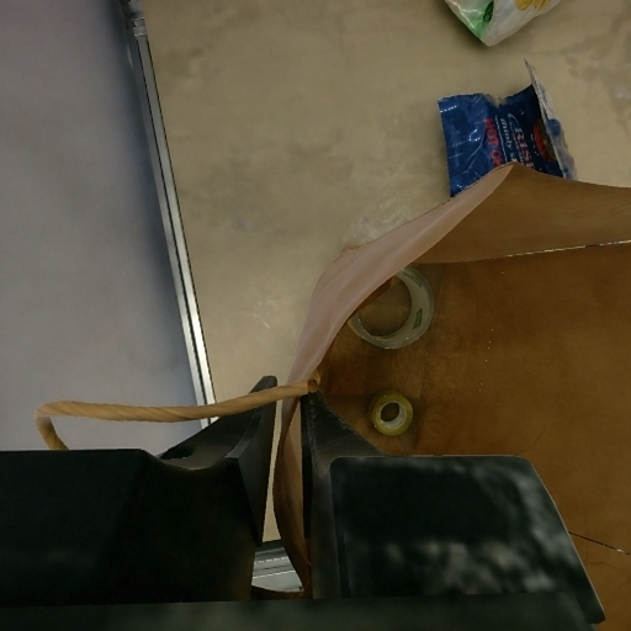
Where along the depth axis is pixel <122, 212>, counting from the camera? I need it in inches. Leave out the unit. -> 14.5
Where along the depth axis is pixel <102, 338>, counting from the camera? I need it in inches. Leave out the unit. -> 11.8
Where along the depth axis is pixel <556, 420>, counting from the camera? I need it in inches. Leave out the unit. -> 10.4
Where along the depth axis is pixel <606, 412>, counting from the camera? I need it in inches. Leave out the unit. -> 9.1
Where along the depth axis is pixel <86, 81>, counting from the camera? I need it in inches. Leave out the unit. -> 13.5
